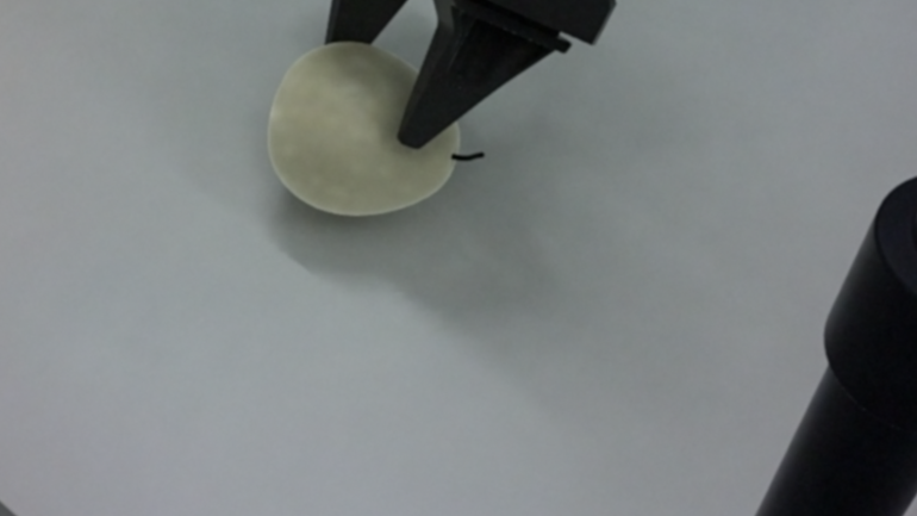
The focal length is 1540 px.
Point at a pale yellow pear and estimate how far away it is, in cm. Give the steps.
Pixel: (317, 125)
Opposite edges: (297, 60), (411, 203)
Apparent size = √((411 − 297)² + (203 − 60)²) = 183 px
True size ≈ 7.9 cm
Distance from the camera = focal length × true size / apparent size = 1540 × 7.9 / 183 = 66.5 cm
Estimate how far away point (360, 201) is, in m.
0.660
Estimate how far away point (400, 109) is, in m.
0.649
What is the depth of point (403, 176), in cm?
65.2
